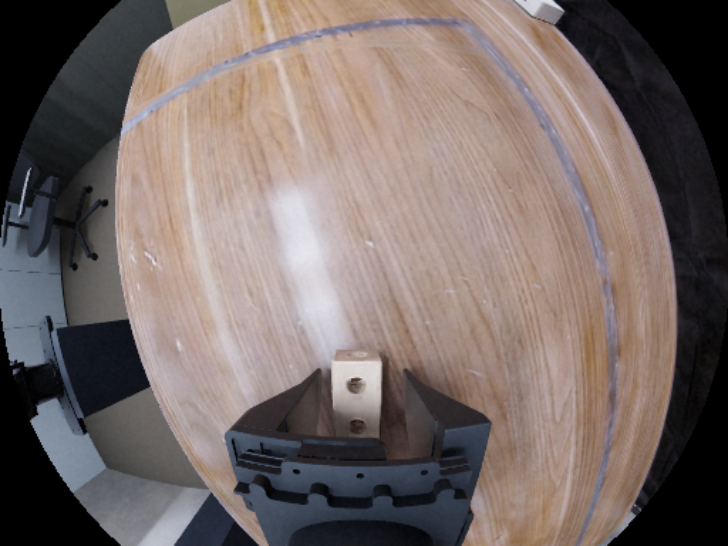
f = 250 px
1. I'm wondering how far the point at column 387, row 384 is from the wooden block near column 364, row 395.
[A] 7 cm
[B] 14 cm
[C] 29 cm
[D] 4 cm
D
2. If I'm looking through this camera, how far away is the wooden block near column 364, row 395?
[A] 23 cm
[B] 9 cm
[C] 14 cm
C
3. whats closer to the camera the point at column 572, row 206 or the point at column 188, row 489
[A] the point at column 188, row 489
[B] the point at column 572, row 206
B
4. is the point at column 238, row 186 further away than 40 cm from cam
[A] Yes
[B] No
B
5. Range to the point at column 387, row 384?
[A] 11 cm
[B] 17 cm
B
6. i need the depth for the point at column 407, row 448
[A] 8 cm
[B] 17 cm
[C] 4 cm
B
